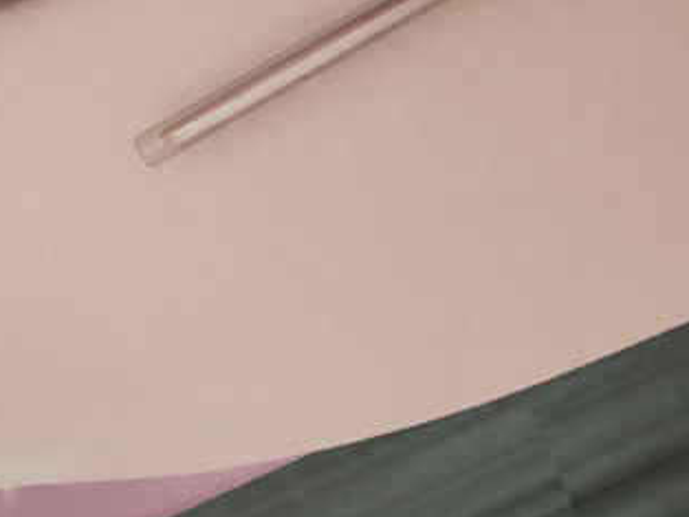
From where the picture was taken, point x=489, y=251 is about 7.6 in away.
Of point x=130, y=29 and point x=447, y=478, the lower depth value goes to point x=130, y=29.
The camera depth at point x=465, y=196 is 7.6 in.
Point x=97, y=375 appears at a camera distance of 7.5 in.
Looking at point x=635, y=493 and point x=124, y=436, the one further back is point x=635, y=493.
Between point x=489, y=251 and point x=124, y=436, the distance is 3.2 in.
